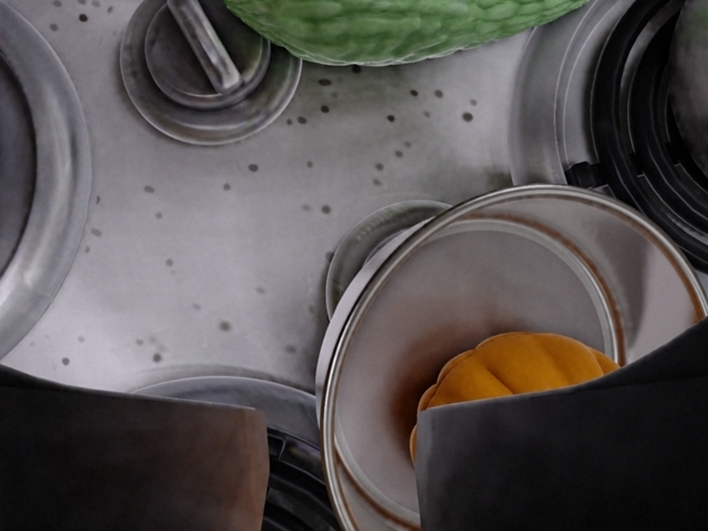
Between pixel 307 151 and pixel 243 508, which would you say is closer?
pixel 243 508

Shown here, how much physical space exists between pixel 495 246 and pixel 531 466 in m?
0.124

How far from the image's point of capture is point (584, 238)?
0.525 ft

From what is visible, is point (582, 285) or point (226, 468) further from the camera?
point (582, 285)

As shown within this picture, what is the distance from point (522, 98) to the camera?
18.1 centimetres

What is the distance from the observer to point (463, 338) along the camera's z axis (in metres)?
0.161

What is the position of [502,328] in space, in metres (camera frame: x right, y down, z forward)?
(0.037, 0.016, 0.163)

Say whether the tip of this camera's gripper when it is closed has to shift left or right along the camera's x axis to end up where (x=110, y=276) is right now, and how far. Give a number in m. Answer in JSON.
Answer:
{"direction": "left", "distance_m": 0.066}

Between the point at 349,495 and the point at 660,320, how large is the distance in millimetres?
85

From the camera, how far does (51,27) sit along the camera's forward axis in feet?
0.624

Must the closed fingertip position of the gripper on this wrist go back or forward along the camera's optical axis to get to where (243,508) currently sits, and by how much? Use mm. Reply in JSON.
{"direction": "back", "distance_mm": 20}

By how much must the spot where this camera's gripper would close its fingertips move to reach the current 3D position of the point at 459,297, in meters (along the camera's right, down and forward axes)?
(0.028, -0.018, 0.062)

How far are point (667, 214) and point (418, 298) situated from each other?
7.7 cm

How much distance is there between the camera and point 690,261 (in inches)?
6.53

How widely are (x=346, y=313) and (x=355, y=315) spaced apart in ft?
0.044

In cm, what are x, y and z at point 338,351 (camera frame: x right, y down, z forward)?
(-0.3, 1.6, 12.2)

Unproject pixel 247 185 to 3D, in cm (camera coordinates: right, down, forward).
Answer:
(-3.0, -2.3, 18.5)

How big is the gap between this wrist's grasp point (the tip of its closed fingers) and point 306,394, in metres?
0.078

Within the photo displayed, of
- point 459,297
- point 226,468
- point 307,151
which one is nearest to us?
point 226,468

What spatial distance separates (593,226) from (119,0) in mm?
147

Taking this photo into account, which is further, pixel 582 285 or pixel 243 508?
pixel 582 285

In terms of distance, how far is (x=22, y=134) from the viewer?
0.592 feet

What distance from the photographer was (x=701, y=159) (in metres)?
0.158

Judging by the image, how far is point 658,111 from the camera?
0.599ft

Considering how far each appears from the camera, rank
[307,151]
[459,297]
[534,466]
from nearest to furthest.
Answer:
1. [534,466]
2. [459,297]
3. [307,151]

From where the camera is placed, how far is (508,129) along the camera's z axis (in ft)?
0.609

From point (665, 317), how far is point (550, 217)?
1.44 inches
